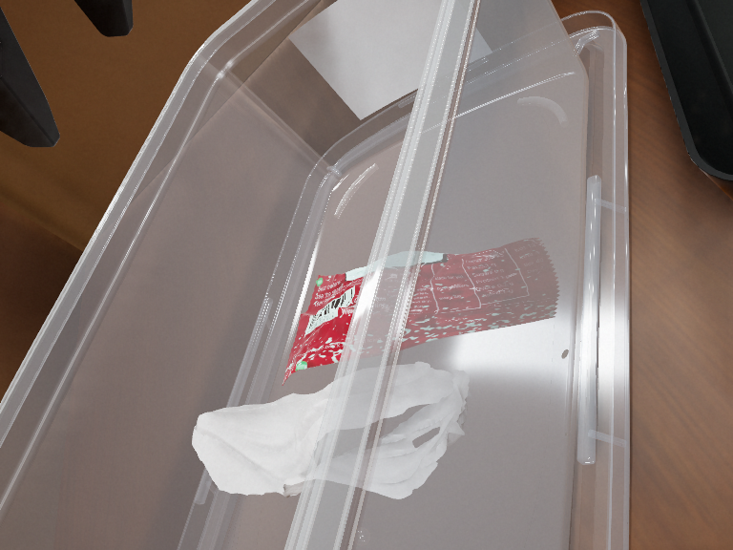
Order the spot at pixel 678,202 and the clear plastic container at 606,103 by distance to the camera: which is closest? the spot at pixel 678,202
How far does the spot at pixel 689,272 lie from the point of view of this shot? 22.9 centimeters
How far away does the spot at pixel 631,137 sit from the point where this was shot? 28.0 centimeters
How far is the spot at pixel 713,101 from where the picture was taken? 23.7 centimeters
Under 48 centimeters from the camera, the spot at pixel 641,127? (yes/no) yes
how far away is the spot at pixel 256,471 from the camera in this shot 25.8 centimeters
